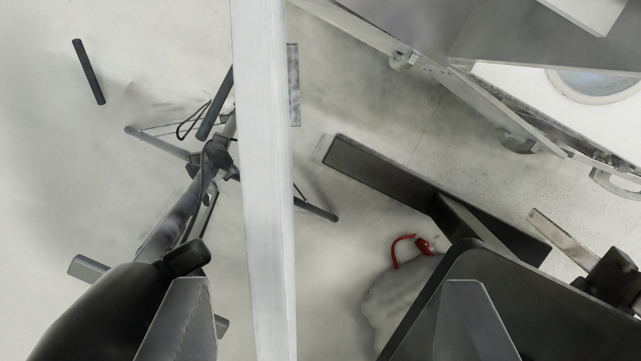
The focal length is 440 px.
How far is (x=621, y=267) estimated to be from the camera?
1.256ft

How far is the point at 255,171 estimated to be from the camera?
10.0 centimetres

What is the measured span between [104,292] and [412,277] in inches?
37.96

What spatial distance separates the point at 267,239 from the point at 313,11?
2.525ft

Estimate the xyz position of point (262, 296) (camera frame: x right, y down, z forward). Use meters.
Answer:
(-0.014, 0.029, 0.109)

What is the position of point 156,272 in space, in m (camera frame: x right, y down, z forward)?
(-0.069, 0.039, 0.185)

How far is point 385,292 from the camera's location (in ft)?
3.48

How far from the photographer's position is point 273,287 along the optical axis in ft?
0.36

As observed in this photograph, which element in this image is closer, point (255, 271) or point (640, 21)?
point (255, 271)

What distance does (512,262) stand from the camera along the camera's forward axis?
0.32m

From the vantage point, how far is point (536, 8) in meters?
0.42

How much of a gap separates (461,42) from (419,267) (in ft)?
2.10

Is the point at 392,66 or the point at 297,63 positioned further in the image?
the point at 392,66

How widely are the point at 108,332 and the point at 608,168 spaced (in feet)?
2.42

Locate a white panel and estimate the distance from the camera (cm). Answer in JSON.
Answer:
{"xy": [271, 58], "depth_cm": 9.6}

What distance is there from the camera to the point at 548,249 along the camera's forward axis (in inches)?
42.19

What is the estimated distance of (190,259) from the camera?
190 mm
